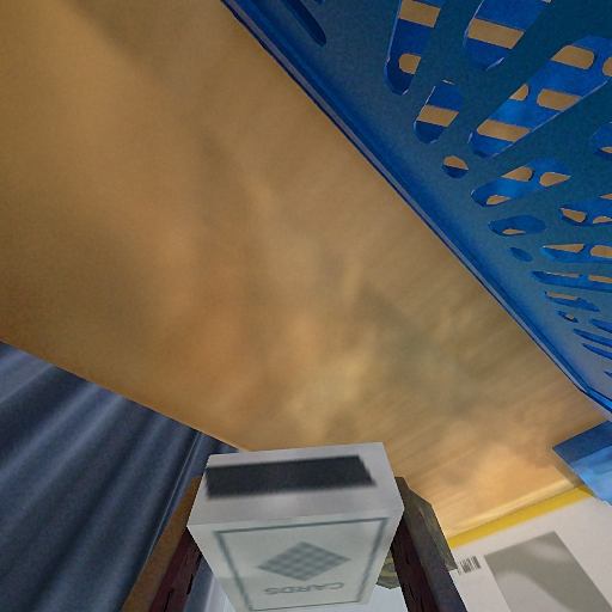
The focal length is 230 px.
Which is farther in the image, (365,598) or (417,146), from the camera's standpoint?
(365,598)

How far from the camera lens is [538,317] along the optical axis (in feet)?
0.325

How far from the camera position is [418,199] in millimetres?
80

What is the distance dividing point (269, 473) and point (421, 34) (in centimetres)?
13.8

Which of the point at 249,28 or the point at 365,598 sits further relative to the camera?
the point at 365,598

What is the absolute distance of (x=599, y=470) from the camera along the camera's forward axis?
15.8 cm

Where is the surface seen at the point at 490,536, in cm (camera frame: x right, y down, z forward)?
(17.2, 21.4, 21.2)

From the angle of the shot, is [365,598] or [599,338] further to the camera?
[599,338]

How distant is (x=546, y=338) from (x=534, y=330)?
0.013 meters

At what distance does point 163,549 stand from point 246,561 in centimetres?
2.8

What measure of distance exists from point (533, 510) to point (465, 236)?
0.913 ft

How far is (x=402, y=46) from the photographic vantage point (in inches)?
2.61

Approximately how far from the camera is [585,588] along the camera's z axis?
16.4 centimetres

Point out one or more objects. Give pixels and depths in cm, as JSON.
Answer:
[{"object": "blue plastic container", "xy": [411, 150], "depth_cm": 6.4}]

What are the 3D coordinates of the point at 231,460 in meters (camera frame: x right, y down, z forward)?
(-0.025, 0.051, 0.076)

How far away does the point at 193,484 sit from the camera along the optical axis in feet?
0.263

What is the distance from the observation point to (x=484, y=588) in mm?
197

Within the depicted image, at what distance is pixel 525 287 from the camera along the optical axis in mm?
84
